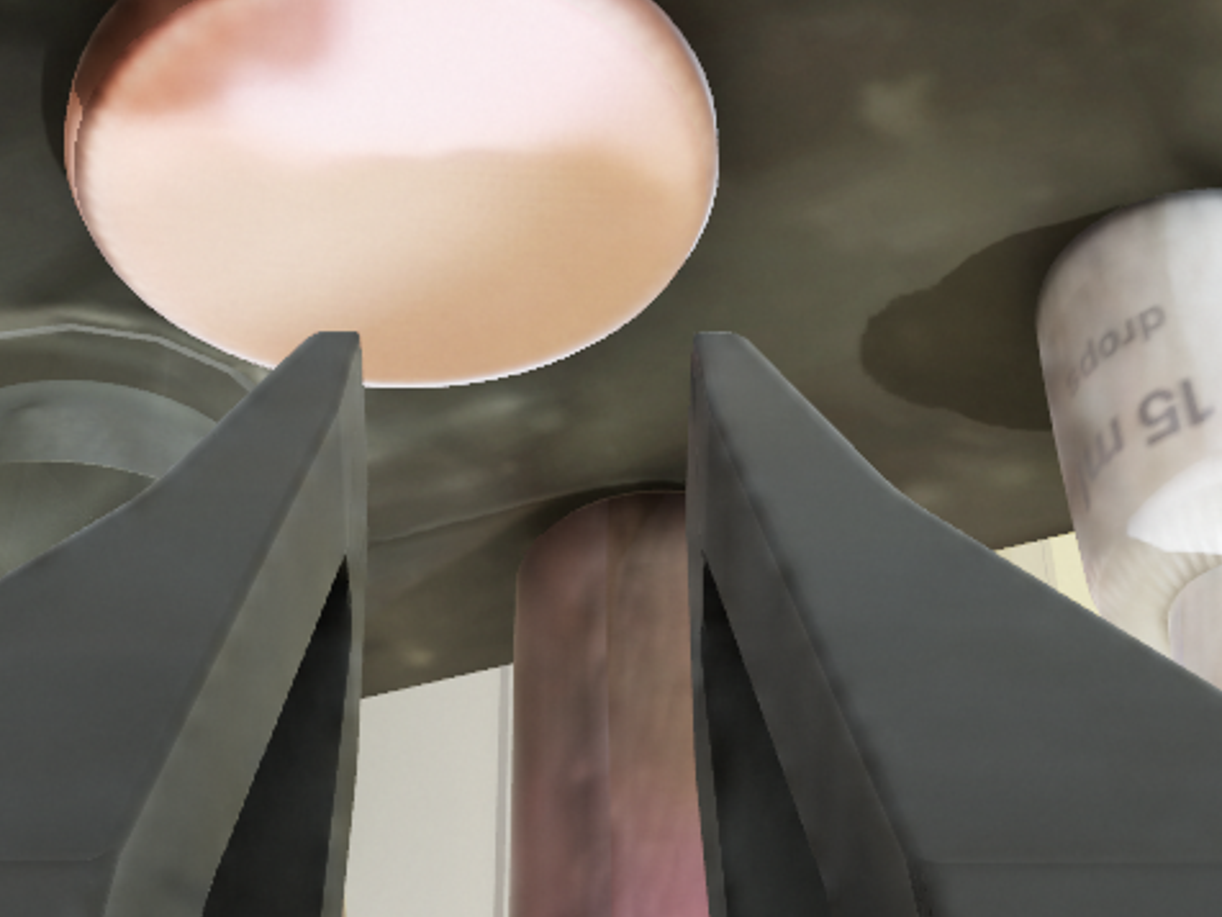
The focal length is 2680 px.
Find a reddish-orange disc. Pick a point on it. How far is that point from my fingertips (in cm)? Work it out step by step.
Where the fingertips would meet: pixel (527, 416), depth ≈ 16.4 cm
Reddish-orange disc: pixel (501, 155), depth ≈ 23.2 cm
Ahead = object depth - fingertip depth = 23.2 - 16.4 = 6.8 cm
Right of the fingertips ≈ -0.3 cm
Down from the fingertips ≈ -1.8 cm
Total distance = √(ahead² + right² + down²) = √(6.8² + (-0.3)² + (-1.8)²) = 7.0 cm
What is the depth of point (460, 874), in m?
0.518
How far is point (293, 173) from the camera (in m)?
0.234
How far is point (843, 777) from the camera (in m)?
0.101
